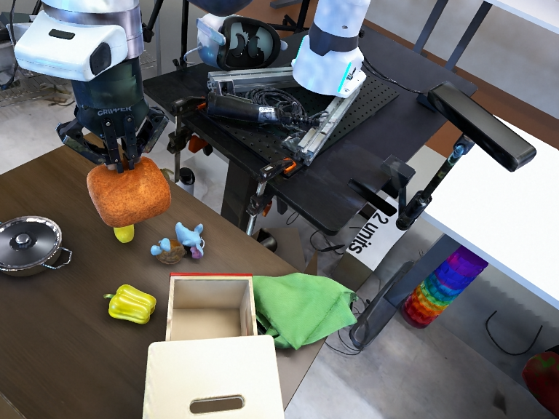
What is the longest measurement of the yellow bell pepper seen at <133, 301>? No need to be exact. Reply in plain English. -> Around 0.07 meters, longest side.
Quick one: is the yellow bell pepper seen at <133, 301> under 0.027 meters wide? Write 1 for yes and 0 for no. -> 0
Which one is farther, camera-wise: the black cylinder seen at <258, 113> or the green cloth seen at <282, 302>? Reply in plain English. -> My answer is the black cylinder.
